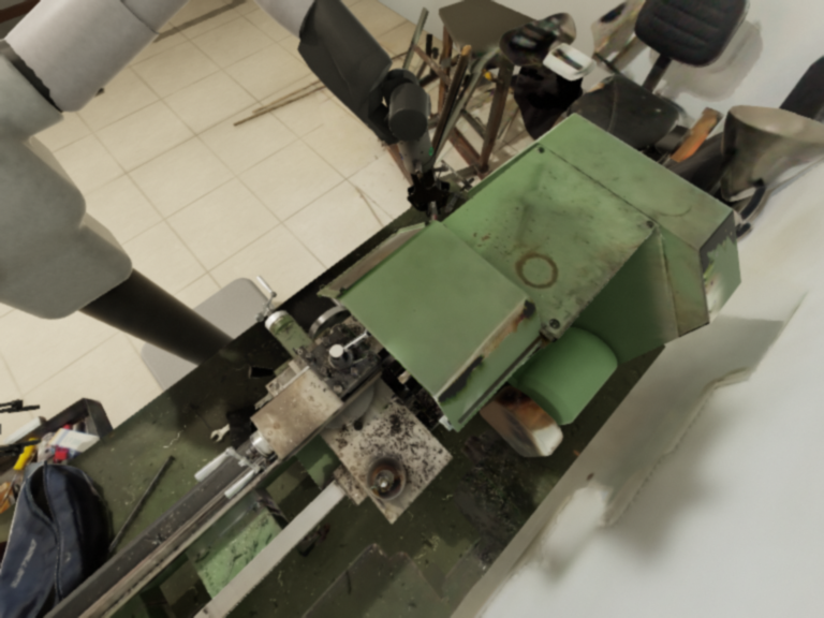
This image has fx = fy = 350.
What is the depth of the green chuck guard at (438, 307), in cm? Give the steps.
True size ≈ 12.8 cm
Edges: (392, 355), (486, 260)
Apparent size = √((486 - 392)² + (355 - 260)²) = 134 px
Distance from the camera = focal length × true size / apparent size = 350 × 12.8 / 134 = 33.4 cm
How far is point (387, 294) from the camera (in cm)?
31.9
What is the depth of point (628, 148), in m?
0.434
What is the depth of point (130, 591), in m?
0.431
